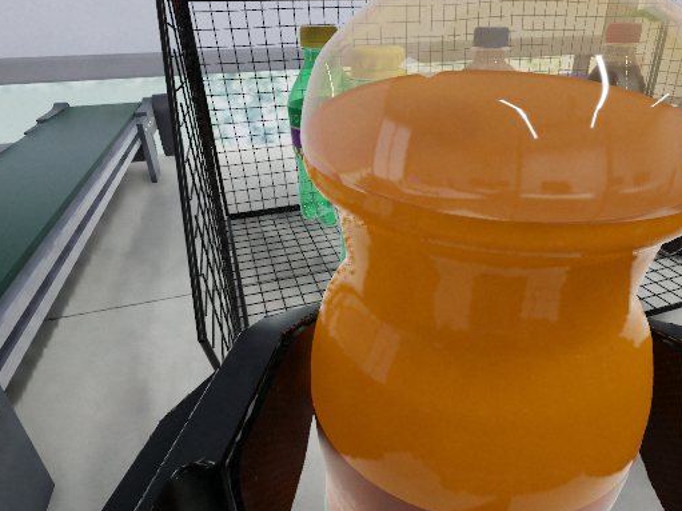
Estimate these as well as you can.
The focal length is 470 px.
(1) Give the depth of the black wire rack @ (179, 3) relative to the camera.
(1) 12.8 centimetres
(2) 83.6 centimetres
(3) 44.7 centimetres
(4) 23.9 centimetres
Solution: 4
(2) Of the two, point (195, 371) and point (259, 496), which is closest to the camera?
(1) point (195, 371)
(2) point (259, 496)
Solution: 2
(3) point (299, 374) further from lens than the orange soda bottle @ (530, 391)
(1) No
(2) Yes
Solution: 2
(4) hey which is further back, point (330, 422) or point (91, 163)
(1) point (91, 163)
(2) point (330, 422)
Solution: 1
(5) Quick one: depth of point (398, 456)?
(1) 2.3 centimetres
(2) 6.4 centimetres
(3) 3.8 centimetres
Solution: 2
(6) Camera distance of point (219, 391)?
(1) 3.6 centimetres
(2) 6.5 centimetres
(3) 11.8 centimetres
Solution: 2
